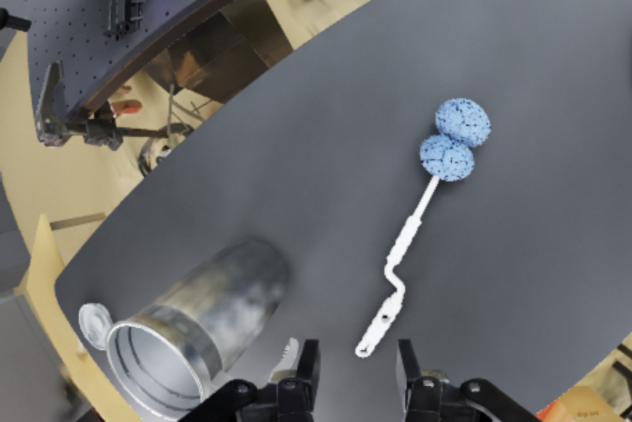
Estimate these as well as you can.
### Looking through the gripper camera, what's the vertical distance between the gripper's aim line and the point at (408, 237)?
1.9 cm up

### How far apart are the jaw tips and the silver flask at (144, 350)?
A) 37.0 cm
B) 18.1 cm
B

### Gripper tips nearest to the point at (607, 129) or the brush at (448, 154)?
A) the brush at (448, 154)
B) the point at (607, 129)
A

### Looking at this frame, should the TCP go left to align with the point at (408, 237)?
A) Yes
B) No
B

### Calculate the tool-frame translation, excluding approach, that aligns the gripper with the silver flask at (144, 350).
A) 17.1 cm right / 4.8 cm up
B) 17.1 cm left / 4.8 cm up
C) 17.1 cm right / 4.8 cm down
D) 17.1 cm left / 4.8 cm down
D

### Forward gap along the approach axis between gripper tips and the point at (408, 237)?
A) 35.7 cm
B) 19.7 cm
B

